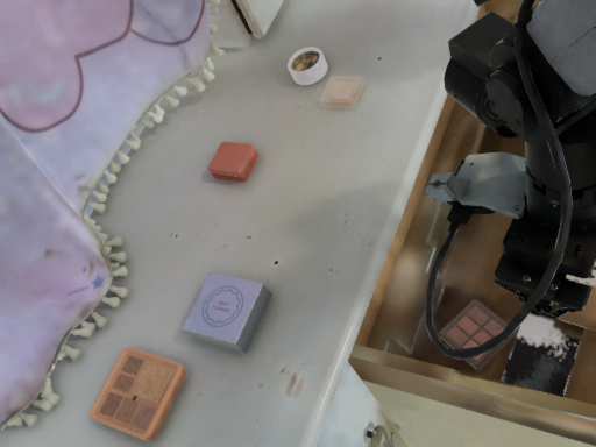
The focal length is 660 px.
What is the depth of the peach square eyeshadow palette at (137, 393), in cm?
58.8
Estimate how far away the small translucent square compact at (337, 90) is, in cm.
78.5
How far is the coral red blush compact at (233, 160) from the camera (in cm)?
75.7
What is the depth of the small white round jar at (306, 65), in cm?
78.5
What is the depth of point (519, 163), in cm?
52.2
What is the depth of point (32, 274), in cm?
64.1
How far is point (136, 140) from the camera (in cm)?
82.7
